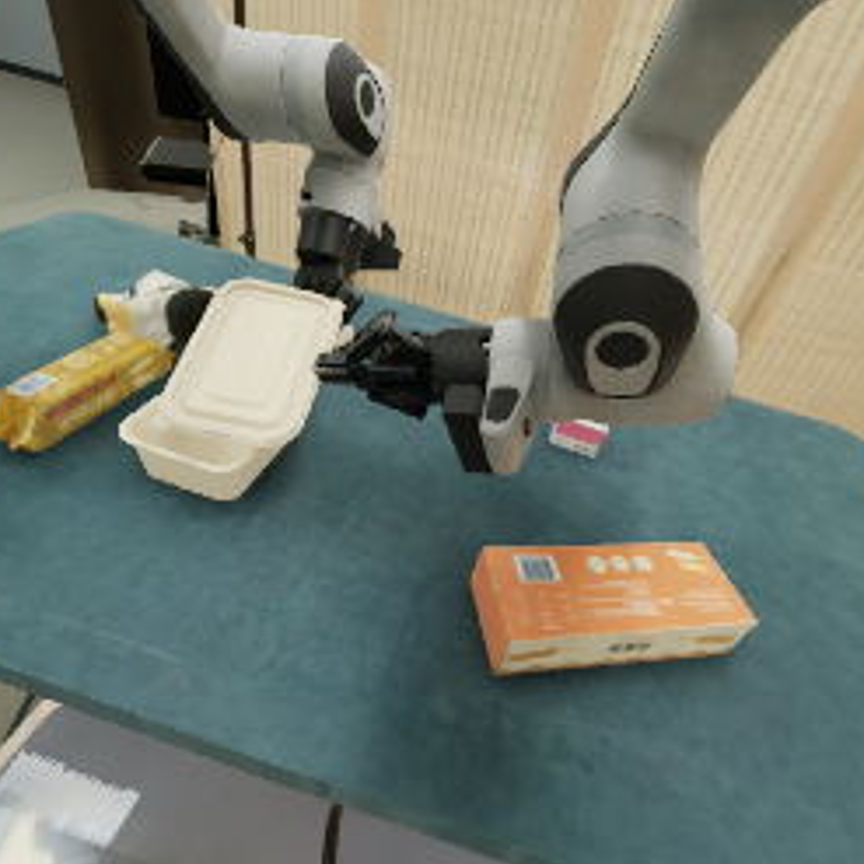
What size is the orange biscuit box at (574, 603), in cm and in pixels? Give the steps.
Physical size ≈ 23.1 cm
Opposite edges: (479, 612), (734, 588)
Apparent size = √((734 - 479)² + (612 - 588)²) = 256 px
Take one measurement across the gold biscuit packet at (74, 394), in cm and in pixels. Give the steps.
Physical size ≈ 6.7 cm
Opposite edges: (54, 360), (89, 419)
Apparent size = √((89 - 54)² + (419 - 360)²) = 69 px
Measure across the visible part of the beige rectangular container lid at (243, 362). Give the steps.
Physical size ≈ 13.0 cm
Opposite edges: (189, 343), (317, 389)
Apparent size = √((317 - 189)² + (389 - 343)²) = 136 px
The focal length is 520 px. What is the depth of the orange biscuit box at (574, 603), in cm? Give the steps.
Distance = focal length × physical size / apparent size = 520 × 23.1 / 256 = 46.9 cm
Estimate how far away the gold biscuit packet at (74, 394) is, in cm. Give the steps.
Distance = focal length × physical size / apparent size = 520 × 6.7 / 69 = 50.5 cm
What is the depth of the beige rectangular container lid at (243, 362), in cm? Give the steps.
Distance = focal length × physical size / apparent size = 520 × 13.0 / 136 = 49.7 cm
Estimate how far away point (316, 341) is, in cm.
51.8
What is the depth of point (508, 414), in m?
0.385
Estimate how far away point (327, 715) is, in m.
0.373
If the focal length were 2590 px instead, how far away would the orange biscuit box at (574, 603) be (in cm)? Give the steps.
Distance = focal length × physical size / apparent size = 2590 × 23.1 / 256 = 233.7 cm
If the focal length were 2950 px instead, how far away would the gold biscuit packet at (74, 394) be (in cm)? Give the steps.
Distance = focal length × physical size / apparent size = 2950 × 6.7 / 69 = 286.4 cm
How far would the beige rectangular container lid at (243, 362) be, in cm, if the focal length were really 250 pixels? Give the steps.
Distance = focal length × physical size / apparent size = 250 × 13.0 / 136 = 23.9 cm
